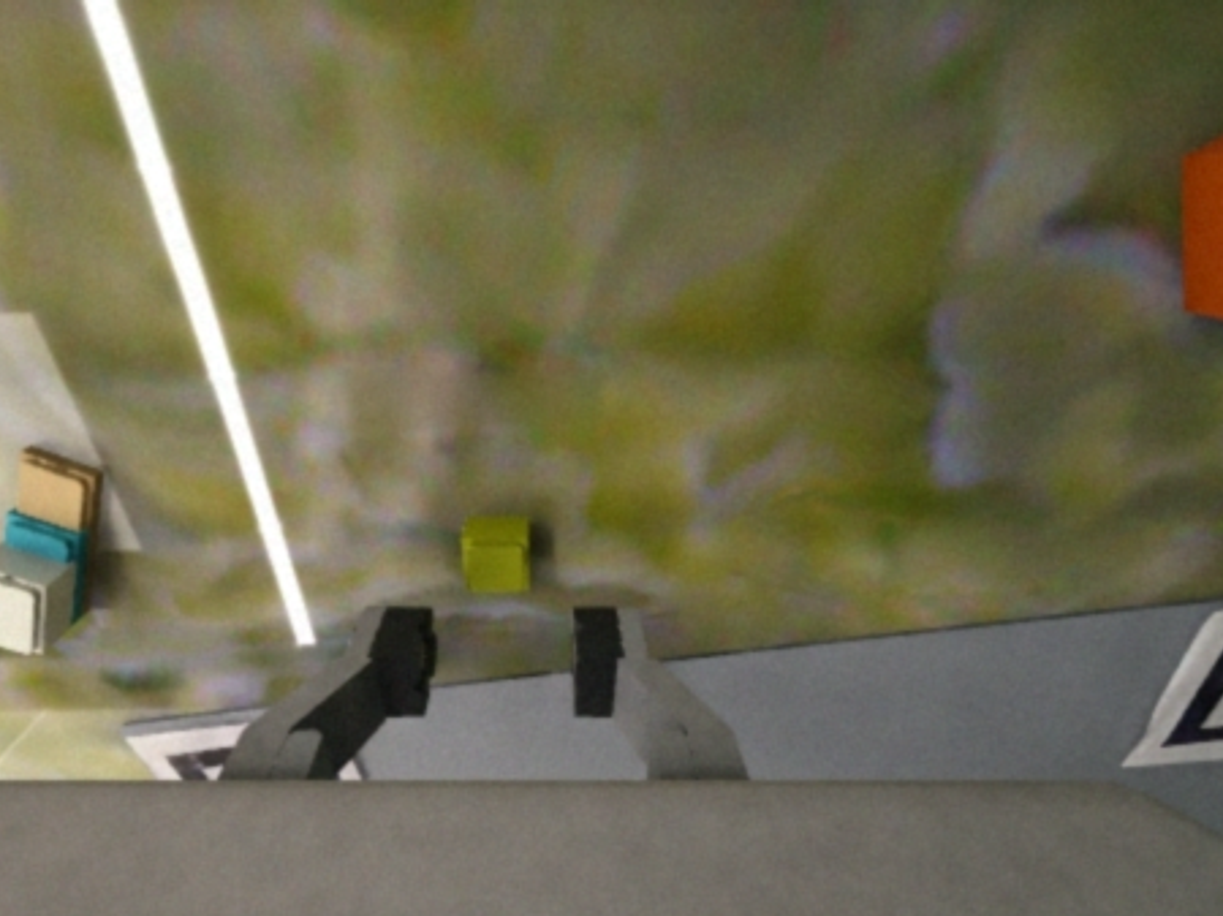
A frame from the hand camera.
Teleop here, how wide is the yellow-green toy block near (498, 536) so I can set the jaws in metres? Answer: about 0.016 meters
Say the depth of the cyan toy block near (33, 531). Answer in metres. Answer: about 0.128 meters
